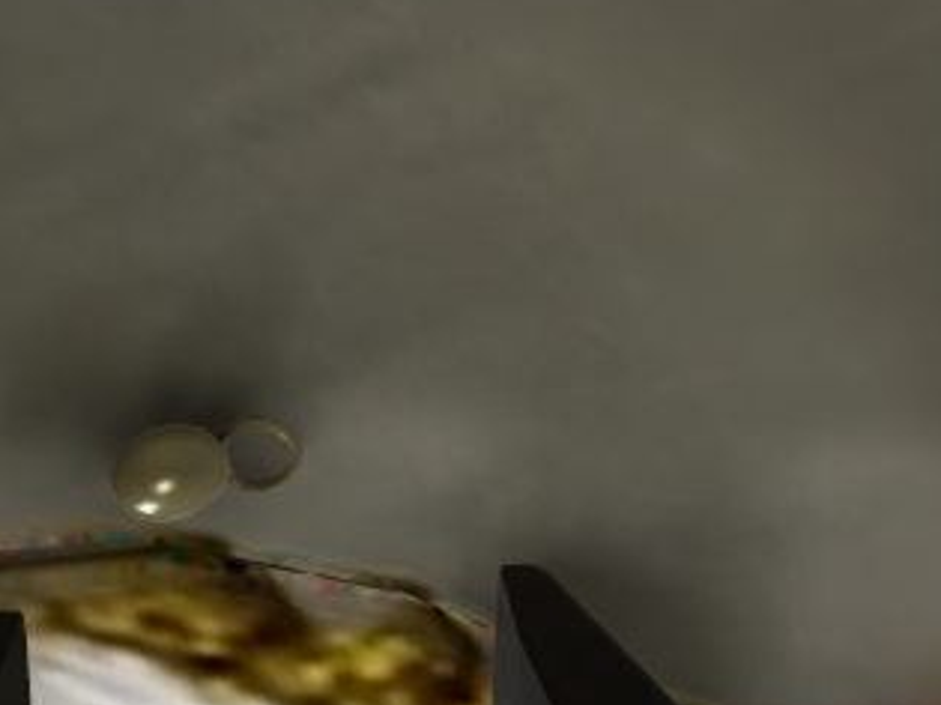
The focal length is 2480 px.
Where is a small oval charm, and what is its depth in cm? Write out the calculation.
Pixel: (174, 464)
Edge pixels: (111, 490), (295, 433)
Apparent size = sqrt((295 - 111)**2 + (490 - 433)**2) = 193 px
True size ~ 1.5 cm
Depth = focal length * true size / apparent size = 2480 * 1.5 / 193 = 19.3 cm
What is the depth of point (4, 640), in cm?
15.8
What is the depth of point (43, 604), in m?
0.197
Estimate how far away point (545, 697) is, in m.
0.139
